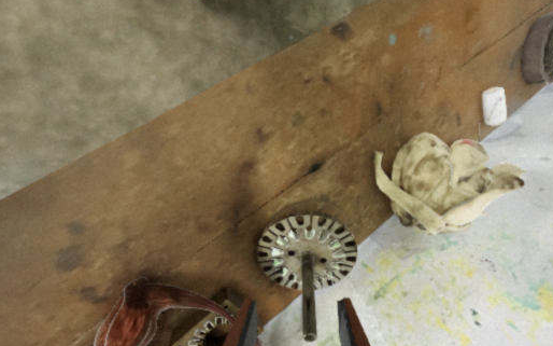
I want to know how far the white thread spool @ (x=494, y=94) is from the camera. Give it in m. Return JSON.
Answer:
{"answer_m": 0.352}
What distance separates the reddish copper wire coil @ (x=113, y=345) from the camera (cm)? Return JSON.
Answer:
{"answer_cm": 23.5}
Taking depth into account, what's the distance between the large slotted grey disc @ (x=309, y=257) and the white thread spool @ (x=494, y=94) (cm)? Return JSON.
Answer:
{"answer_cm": 46.5}
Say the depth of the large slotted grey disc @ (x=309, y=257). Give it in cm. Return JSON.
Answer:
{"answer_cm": 27.1}
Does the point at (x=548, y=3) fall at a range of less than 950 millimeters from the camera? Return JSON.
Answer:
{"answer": true}
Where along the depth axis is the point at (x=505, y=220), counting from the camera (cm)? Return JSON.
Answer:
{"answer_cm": 33.0}
